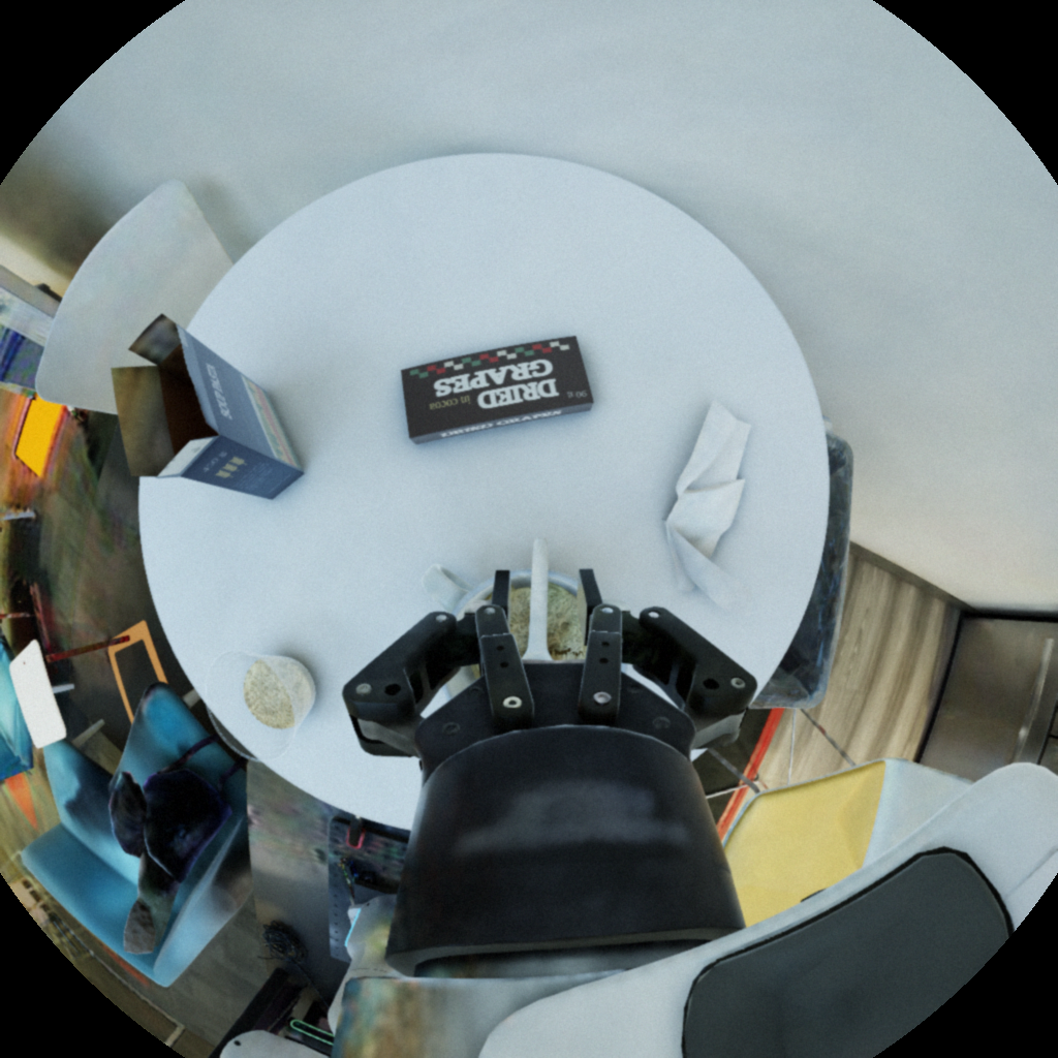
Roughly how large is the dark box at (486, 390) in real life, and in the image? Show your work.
Real size ≈ 15.4 cm
Endpoints: (405, 406), (585, 371)
Size in pixels = √((585 − 405)² + (406 − 371)²) = 183 px
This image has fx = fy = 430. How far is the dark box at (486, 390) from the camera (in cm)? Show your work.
Distance from the camera = focal length × real size ÷ size in pixels = 430 × 15.4 ÷ 183 = 36.2 cm
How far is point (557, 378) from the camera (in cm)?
34.6
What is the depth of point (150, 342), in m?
0.219
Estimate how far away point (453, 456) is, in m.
0.362
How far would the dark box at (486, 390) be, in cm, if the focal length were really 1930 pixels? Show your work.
Distance from the camera = focal length × real size ÷ size in pixels = 1930 × 15.4 ÷ 183 = 162.4 cm
